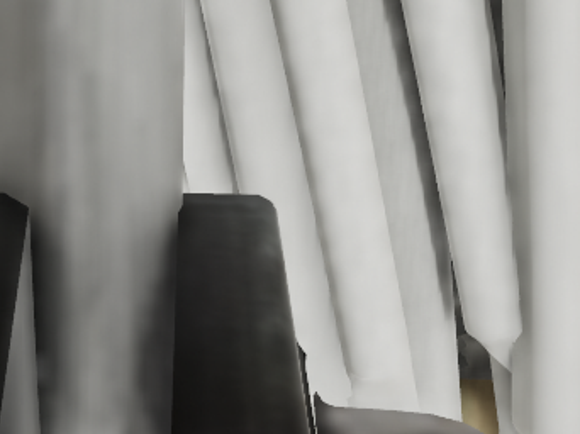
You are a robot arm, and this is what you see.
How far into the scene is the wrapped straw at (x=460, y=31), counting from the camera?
20.0 cm.
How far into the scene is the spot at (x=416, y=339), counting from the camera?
23.7 cm.
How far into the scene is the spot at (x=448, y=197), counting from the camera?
21.5 cm.
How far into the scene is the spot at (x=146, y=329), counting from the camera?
9.0 cm.
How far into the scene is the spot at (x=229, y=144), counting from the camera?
20.9 cm.
